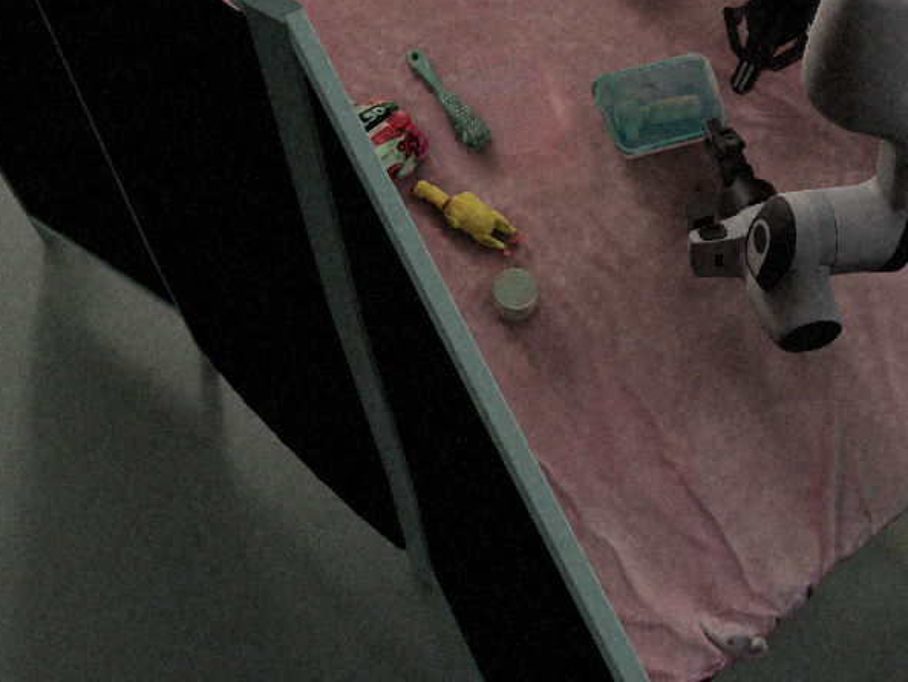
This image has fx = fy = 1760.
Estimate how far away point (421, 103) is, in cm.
226.1
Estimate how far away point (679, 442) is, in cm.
206.9
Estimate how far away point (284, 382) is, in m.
2.225
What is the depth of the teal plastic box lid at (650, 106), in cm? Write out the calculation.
Physical span ≈ 15.1 cm
Opposite edges: (603, 119), (719, 88)
Span in pixels = √((719 - 603)² + (119 - 88)²) = 120 px
Depth = focal length · physical span / span in pixels = 1760 · 15.1 / 120 = 221.5 cm
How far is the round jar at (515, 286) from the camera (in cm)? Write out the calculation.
Physical span ≈ 5.9 cm
Opposite edges: (515, 268), (515, 316)
Span in pixels = 316 - 268 = 48 px
Depth = focal length · physical span / span in pixels = 1760 · 5.9 / 48 = 216.3 cm
